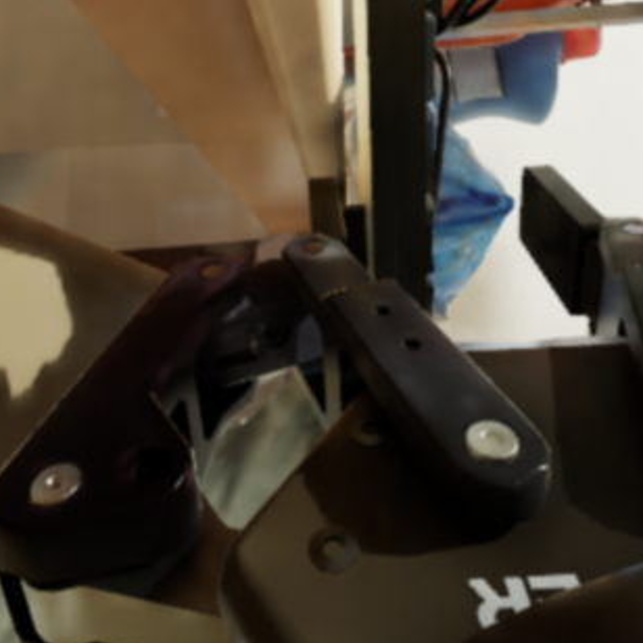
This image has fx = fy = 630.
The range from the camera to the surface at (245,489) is 10 in.
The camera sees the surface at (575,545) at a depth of 3 in.
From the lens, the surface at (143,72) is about 10 in away.
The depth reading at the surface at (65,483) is 3 in.
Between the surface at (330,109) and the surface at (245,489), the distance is 6 in.
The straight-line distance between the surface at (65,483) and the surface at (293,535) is 1 in.
